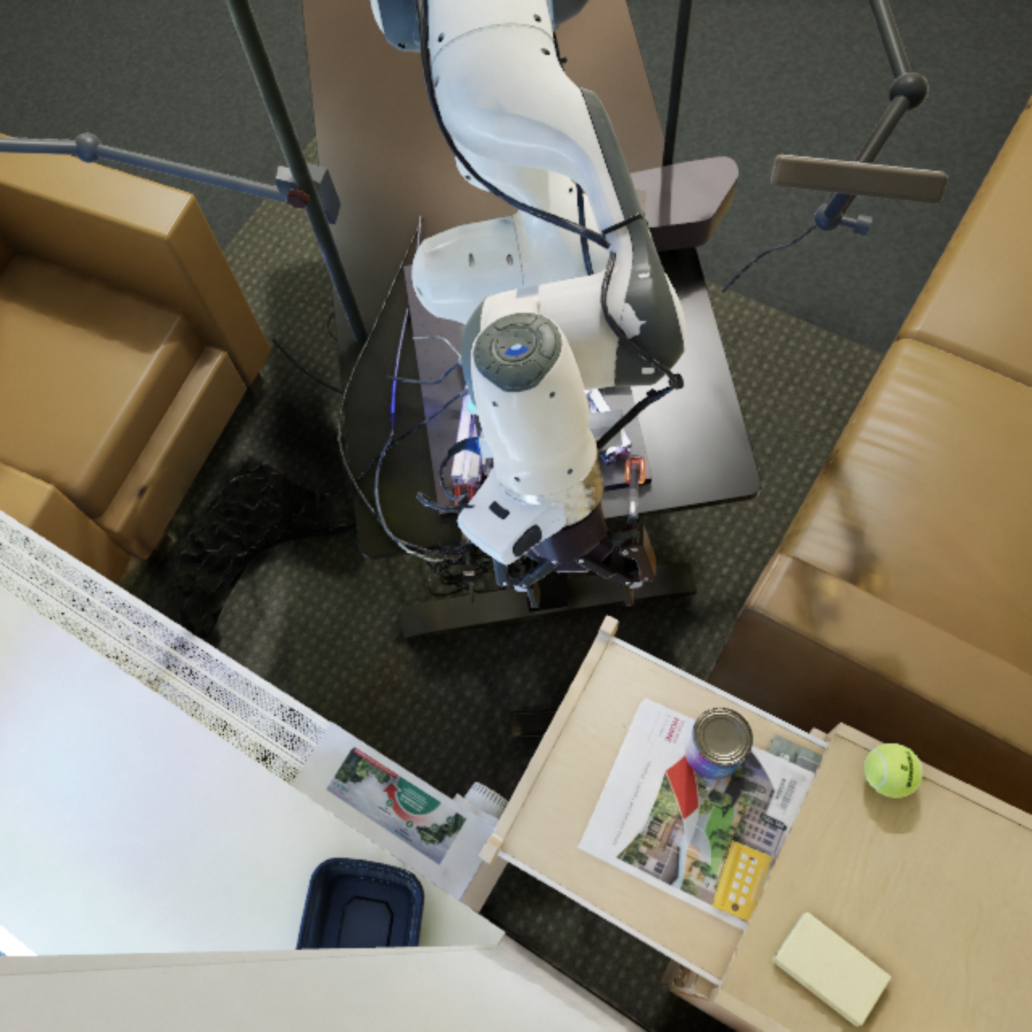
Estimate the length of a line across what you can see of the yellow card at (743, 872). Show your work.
Physical size ≈ 8.6 cm
Edges: (728, 912), (753, 850)
Apparent size = sqrt((753 - 728)^2 + (912 - 850)^2) = 67 px
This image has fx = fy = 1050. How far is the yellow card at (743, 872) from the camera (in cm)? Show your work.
Depth = focal length * physical size / apparent size = 1050 * 8.6 / 67 = 134.8 cm
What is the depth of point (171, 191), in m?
1.997
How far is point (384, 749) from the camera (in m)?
2.214
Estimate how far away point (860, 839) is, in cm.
133.2
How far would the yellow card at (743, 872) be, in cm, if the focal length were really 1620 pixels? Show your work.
Depth = focal length * physical size / apparent size = 1620 * 8.6 / 67 = 207.9 cm
